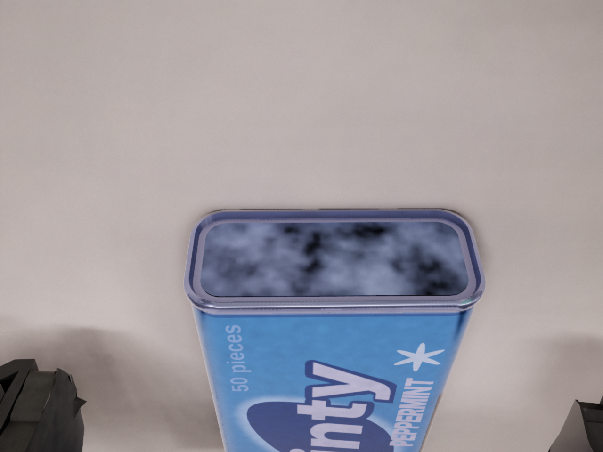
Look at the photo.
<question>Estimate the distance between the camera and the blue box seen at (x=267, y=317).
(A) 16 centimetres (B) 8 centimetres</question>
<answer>(B) 8 centimetres</answer>
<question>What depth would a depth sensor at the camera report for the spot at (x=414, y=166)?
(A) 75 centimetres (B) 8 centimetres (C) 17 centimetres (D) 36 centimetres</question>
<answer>(B) 8 centimetres</answer>
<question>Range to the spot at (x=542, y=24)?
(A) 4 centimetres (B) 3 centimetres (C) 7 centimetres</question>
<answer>(C) 7 centimetres</answer>
